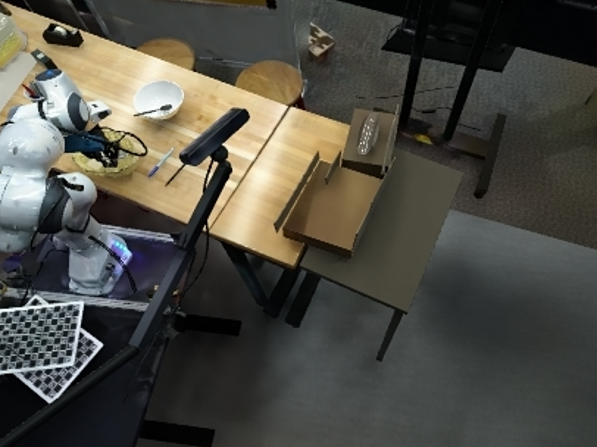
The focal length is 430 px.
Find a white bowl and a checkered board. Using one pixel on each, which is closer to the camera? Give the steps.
White bowl: at (143, 102), depth ~ 158.1 cm
Checkered board: at (52, 324), depth ~ 131.3 cm
Comparison: 131.3 < 158.1
Closer: checkered board
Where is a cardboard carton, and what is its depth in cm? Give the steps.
Position in the image: (334, 218)
Edge pixels: (301, 179), (372, 212)
Apparent size = sqrt((372 - 301)**2 + (212 - 179)**2) = 78 px
Real size ~ 24.8 cm
Distance from the camera = focal length * real size / apparent size = 430 * 24.8 / 78 = 136.7 cm
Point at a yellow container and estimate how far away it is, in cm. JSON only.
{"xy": [16, 44], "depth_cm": 171.9}
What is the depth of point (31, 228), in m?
0.882
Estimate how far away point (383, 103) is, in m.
2.880
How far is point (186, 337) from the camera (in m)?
2.184
